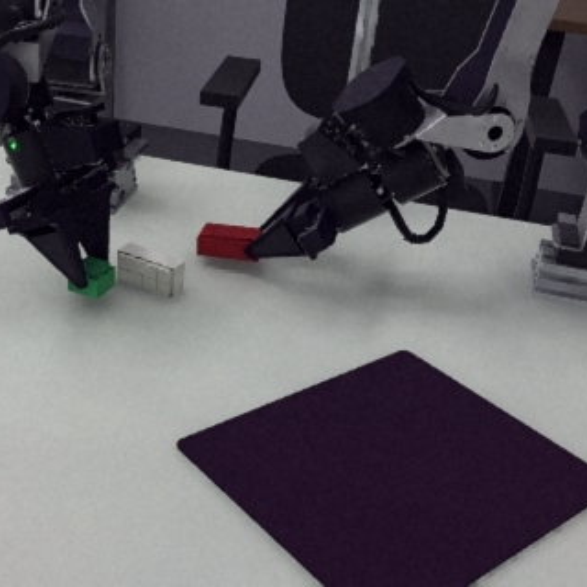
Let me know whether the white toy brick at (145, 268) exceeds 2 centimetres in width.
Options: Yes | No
Yes
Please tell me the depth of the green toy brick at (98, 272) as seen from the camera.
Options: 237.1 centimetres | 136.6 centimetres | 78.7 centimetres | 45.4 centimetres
78.7 centimetres
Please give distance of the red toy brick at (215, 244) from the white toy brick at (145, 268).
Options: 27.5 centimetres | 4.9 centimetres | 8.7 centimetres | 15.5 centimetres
8.7 centimetres
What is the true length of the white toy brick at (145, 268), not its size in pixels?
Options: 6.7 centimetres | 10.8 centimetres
6.7 centimetres
